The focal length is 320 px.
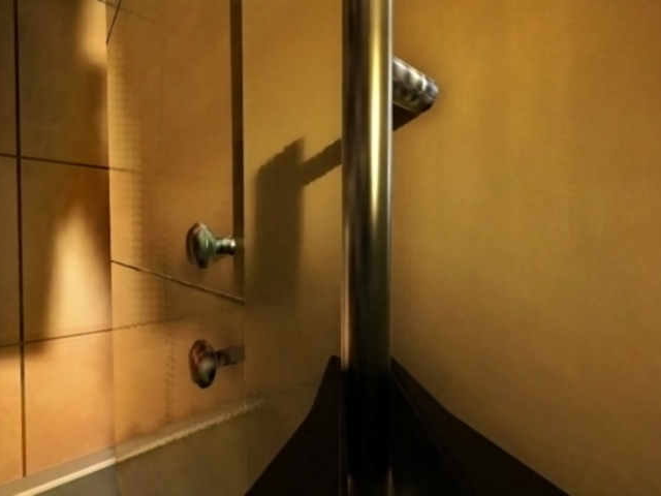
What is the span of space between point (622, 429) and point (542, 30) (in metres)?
0.08

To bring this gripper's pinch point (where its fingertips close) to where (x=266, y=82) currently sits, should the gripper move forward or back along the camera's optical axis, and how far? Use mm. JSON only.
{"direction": "forward", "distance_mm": 66}

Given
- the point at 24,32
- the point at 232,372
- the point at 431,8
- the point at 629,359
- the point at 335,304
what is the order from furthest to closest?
the point at 24,32 → the point at 232,372 → the point at 335,304 → the point at 431,8 → the point at 629,359

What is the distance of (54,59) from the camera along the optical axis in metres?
0.62

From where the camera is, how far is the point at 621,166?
0.06m

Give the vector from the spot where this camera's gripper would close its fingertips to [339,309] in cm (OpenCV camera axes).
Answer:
(-0.6, -1.2, 3.2)

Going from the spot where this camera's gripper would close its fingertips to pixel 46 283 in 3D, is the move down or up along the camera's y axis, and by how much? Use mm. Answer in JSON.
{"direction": "down", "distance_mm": 36}

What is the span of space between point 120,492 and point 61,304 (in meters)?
0.38

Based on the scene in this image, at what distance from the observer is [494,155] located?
79mm

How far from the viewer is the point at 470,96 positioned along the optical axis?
8.3cm

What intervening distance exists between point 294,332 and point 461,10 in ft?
0.41

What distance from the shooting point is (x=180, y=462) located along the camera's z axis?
0.31 m

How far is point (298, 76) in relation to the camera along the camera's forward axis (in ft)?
0.44

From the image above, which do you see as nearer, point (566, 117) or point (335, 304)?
point (566, 117)

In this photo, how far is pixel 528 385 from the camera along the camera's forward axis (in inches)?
2.95

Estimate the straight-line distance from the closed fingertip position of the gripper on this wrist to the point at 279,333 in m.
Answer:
0.07

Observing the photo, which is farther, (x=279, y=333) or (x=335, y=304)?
(x=279, y=333)

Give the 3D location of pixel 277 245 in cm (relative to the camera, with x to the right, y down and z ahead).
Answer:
(-2.6, -0.1, 15.0)

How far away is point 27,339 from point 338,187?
791mm

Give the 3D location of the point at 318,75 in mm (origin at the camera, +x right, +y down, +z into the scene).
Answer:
(-5, -68, 126)

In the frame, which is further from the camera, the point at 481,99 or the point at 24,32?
the point at 24,32

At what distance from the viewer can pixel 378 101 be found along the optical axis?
0.07 m

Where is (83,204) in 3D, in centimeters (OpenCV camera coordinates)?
(-52.5, -9.3, 65.6)

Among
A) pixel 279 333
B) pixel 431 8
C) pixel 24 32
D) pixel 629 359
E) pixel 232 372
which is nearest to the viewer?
pixel 629 359

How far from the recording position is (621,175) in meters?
0.06

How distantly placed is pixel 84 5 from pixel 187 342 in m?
0.80

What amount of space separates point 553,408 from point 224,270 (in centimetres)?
19.6
